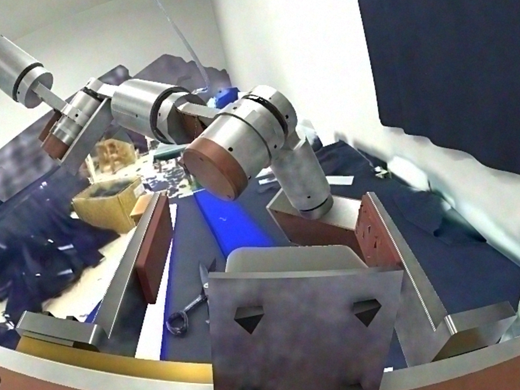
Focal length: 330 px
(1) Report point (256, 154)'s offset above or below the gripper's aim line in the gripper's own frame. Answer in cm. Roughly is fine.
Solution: 4 down
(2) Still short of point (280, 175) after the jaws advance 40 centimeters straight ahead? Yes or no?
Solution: No.
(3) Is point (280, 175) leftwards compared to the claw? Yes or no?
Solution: No.
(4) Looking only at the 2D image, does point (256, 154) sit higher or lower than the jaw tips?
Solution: Higher.
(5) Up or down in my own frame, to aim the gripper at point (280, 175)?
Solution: down
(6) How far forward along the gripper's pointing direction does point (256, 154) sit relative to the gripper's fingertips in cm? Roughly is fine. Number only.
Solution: 14
